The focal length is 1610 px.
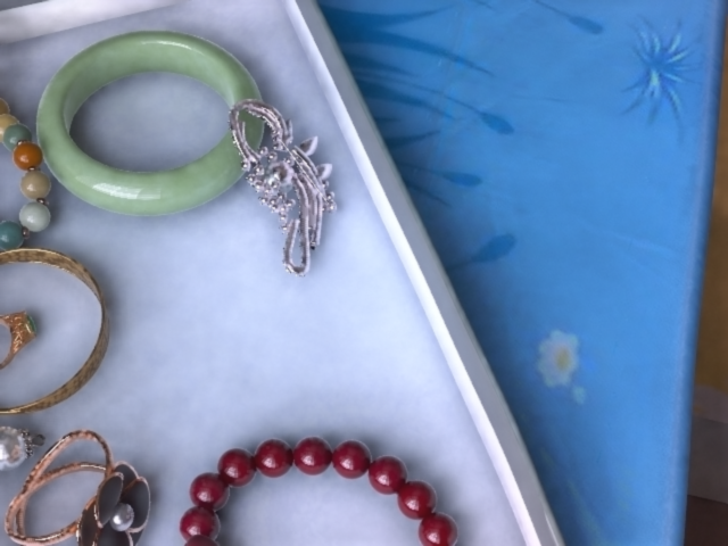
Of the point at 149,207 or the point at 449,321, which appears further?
the point at 149,207

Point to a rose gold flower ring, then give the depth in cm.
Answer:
(125, 523), 47.7 cm

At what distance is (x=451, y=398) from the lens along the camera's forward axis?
0.527 metres

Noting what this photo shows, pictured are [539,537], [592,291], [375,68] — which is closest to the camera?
[539,537]

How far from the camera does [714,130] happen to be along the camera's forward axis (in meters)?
0.601

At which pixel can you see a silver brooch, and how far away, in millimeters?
(278, 183), 559 millimeters

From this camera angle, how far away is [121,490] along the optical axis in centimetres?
48.0

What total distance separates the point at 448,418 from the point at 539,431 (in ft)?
0.098

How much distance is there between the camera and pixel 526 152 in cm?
59.0

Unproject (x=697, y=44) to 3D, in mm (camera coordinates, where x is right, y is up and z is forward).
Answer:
(129, 88, 622)

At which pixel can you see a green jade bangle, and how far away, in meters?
[199, 61], 0.591 meters

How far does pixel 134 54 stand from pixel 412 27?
0.109m

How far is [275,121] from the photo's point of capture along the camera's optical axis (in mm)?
569

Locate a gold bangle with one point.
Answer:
(24, 253)

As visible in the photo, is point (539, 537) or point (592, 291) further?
point (592, 291)

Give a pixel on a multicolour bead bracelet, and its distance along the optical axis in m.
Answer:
(15,131), 0.564 m

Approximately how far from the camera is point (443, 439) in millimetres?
518

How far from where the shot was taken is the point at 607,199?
22.75 inches

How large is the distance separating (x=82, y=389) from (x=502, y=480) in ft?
0.457

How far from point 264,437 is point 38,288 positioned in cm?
9.7

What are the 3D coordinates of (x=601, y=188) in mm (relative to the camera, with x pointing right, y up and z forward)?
(86, 31, 581)

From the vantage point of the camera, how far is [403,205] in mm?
539

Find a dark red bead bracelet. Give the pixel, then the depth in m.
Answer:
[195,524], 0.483 m
